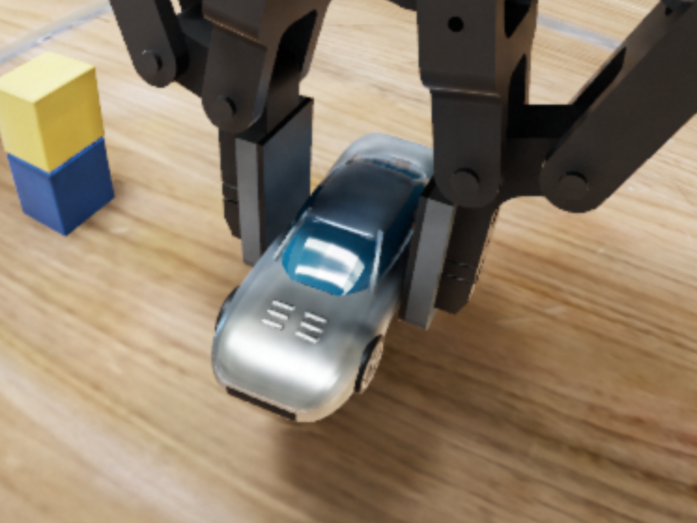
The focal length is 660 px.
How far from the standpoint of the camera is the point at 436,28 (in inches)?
3.66

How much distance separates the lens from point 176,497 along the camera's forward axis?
14.8 cm

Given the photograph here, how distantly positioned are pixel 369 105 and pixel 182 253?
117 millimetres

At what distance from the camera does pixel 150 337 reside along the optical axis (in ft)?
0.602

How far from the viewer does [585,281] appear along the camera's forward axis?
8.21 inches

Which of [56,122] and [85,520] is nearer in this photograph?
[85,520]

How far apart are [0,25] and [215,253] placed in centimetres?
26.0

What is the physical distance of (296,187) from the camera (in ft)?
0.501

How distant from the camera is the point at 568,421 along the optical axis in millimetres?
167

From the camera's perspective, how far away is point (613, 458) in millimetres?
158

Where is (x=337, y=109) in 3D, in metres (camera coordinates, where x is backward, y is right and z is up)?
(-0.281, -0.006, 0.065)

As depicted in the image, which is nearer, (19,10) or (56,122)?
(56,122)

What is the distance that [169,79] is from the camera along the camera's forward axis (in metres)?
0.127

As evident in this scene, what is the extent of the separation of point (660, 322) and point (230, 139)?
145 mm

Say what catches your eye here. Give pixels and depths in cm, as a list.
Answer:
- blue block [73,182]: 20.6 cm
- grey toy car [348,288]: 13.4 cm
- yellow block [51,122]: 18.8 cm

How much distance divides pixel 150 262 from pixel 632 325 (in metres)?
0.154

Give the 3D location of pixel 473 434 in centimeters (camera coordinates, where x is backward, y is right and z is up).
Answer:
(-16.4, 3.1, -4.5)

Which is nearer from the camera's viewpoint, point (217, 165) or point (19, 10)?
point (217, 165)
